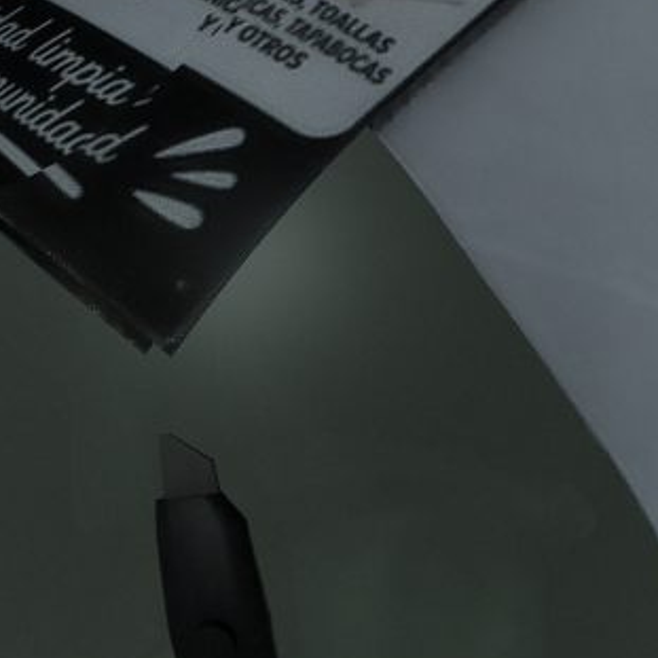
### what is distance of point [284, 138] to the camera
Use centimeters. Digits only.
14

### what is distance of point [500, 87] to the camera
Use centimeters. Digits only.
15

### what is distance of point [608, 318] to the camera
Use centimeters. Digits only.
14

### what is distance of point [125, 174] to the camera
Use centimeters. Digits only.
14

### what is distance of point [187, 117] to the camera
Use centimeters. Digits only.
15

